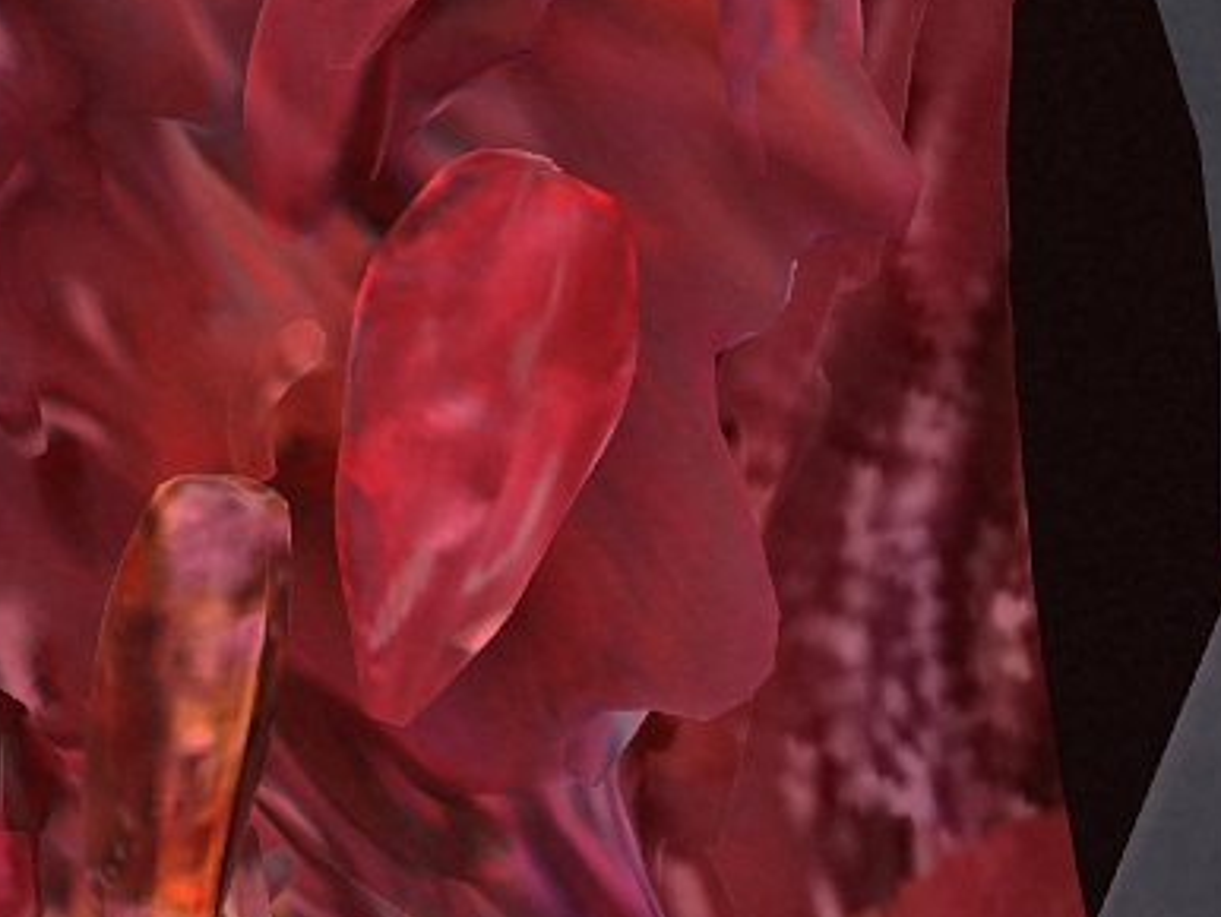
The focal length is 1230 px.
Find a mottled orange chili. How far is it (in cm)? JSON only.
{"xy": [172, 716], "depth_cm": 14.5}
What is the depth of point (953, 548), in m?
0.179
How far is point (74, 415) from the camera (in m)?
0.181
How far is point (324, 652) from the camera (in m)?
0.161
